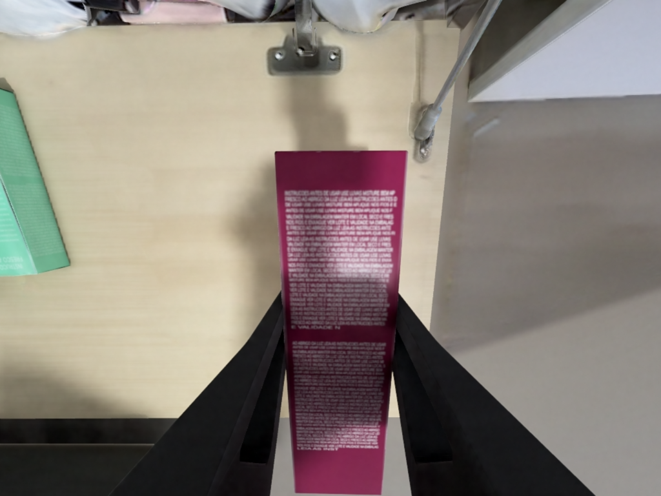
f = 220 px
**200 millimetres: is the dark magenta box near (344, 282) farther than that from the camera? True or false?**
false

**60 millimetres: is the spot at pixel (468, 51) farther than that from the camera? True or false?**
true

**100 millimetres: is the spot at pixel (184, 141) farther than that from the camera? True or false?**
true

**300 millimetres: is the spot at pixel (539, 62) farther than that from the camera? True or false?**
false

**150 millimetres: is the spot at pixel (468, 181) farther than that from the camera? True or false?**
true

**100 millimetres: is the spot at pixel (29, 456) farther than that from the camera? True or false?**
true

